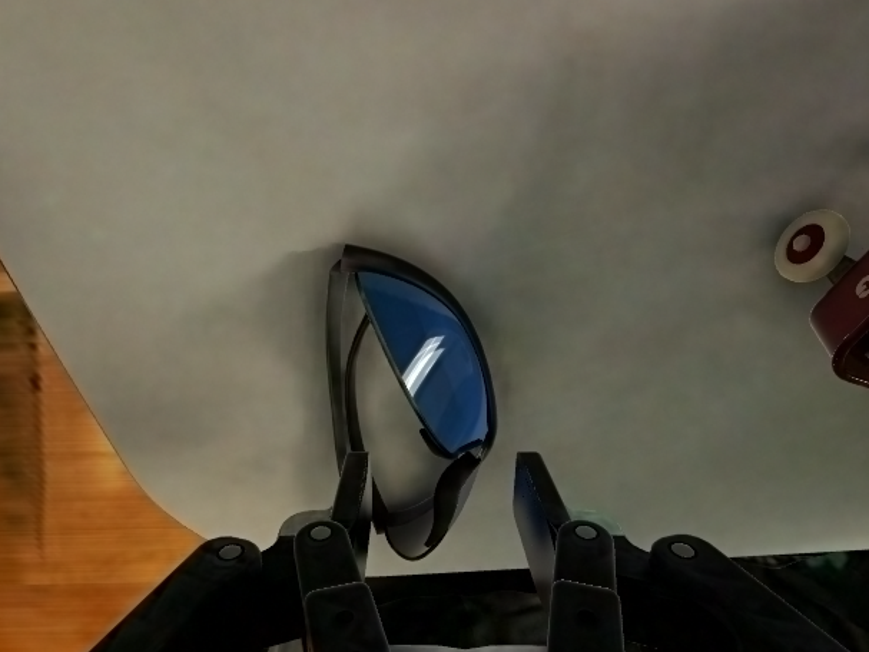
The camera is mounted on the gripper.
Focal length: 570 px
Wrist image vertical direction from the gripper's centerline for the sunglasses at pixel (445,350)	up
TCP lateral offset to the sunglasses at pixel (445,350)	right: 1 mm
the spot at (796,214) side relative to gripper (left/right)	right
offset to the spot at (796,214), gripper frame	right: 105 mm, then up: 75 mm, then forward: 21 mm
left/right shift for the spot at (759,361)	right: 115 mm
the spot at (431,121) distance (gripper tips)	100 mm
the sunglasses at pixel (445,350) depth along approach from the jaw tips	11 mm
